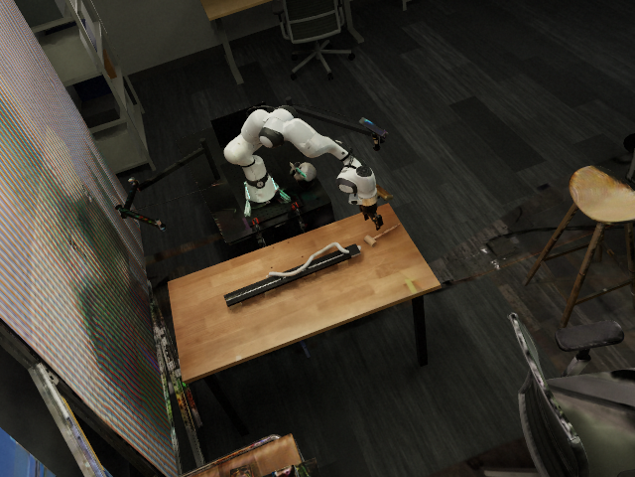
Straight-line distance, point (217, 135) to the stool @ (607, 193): 2.14 m.
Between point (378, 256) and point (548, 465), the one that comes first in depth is point (548, 465).
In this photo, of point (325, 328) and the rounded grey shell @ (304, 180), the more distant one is the rounded grey shell @ (304, 180).
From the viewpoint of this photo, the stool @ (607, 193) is 2.57 m away.
